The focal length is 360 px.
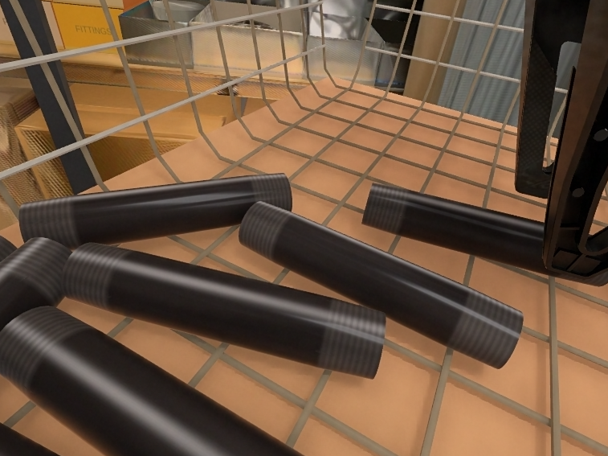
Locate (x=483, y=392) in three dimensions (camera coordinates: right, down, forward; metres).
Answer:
(0.055, 0.050, 0.109)

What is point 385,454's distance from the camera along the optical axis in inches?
3.64

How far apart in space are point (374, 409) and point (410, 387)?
0.048 feet

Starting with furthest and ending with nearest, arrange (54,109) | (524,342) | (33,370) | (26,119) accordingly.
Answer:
(26,119) → (54,109) → (524,342) → (33,370)

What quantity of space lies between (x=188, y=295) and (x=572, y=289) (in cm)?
14.9

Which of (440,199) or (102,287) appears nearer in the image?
(102,287)

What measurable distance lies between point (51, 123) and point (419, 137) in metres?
0.615

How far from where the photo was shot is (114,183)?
180 mm

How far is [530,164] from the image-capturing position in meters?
0.144

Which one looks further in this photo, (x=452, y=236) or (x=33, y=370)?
(x=452, y=236)

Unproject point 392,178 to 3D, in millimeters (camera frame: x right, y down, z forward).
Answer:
(52, -29, 210)

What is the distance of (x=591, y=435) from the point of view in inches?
4.15

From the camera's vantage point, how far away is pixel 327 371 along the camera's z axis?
0.350ft

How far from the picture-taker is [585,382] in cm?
11.9

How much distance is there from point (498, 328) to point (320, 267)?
56 millimetres

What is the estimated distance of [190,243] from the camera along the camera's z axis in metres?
0.147

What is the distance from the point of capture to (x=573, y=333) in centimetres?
13.4

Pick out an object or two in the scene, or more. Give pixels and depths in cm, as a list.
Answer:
- white wire basket (37, 60): 12.4 cm
